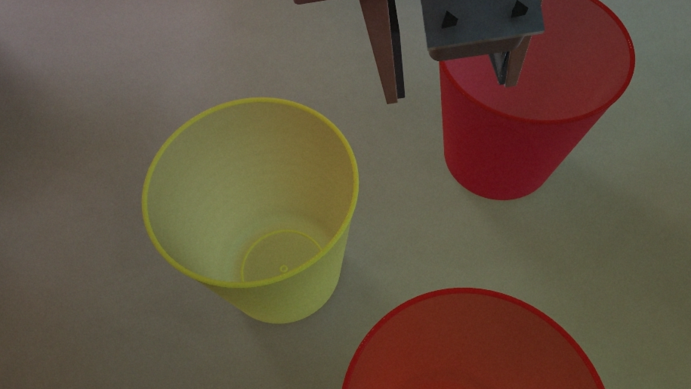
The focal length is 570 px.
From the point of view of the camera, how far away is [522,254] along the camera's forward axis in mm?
265

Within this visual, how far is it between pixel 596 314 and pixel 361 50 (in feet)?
0.617

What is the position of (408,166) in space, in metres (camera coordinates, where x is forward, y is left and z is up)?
(0.291, -0.032, 0.014)

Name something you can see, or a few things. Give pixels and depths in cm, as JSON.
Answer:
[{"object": "yellow plastic cup", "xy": [263, 241], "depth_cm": 27.5}]

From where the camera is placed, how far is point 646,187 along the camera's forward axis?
0.279 m

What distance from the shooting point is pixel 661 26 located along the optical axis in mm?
329

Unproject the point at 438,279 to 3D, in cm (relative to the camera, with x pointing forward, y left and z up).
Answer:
(26.2, -4.3, -3.9)

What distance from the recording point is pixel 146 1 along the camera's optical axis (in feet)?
1.180

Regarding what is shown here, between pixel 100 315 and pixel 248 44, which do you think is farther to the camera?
pixel 248 44

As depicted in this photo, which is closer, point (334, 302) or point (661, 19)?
point (334, 302)

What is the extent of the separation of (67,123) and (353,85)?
16.0 centimetres

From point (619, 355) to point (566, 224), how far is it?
63mm

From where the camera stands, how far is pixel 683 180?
280 millimetres

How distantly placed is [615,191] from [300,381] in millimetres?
175

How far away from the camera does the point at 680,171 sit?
0.927ft

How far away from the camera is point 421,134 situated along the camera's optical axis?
0.986 feet

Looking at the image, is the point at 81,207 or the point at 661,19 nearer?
the point at 81,207

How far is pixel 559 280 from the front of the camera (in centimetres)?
25.8
